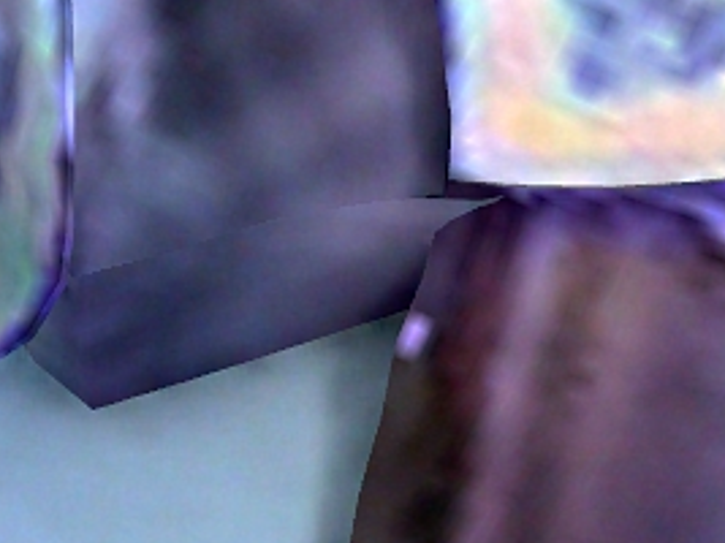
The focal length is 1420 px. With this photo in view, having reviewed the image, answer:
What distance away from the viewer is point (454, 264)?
0.11m

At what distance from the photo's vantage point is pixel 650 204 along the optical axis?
4.36 inches

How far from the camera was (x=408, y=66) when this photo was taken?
0.379 ft

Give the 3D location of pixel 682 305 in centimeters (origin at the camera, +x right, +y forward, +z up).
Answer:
(2.5, 10.7, -0.3)

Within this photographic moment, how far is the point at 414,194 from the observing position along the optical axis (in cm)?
11.1

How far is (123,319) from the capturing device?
0.366ft

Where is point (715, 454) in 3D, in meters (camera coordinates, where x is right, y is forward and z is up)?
(0.026, 0.102, -0.013)

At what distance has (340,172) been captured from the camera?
4.33 inches

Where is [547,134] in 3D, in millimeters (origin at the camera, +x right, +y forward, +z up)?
(14, 110, 11)

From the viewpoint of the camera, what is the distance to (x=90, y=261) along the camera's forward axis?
10.9cm

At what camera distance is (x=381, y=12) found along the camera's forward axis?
0.381ft

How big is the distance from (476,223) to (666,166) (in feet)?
0.05

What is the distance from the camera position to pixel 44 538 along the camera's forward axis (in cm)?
11.5
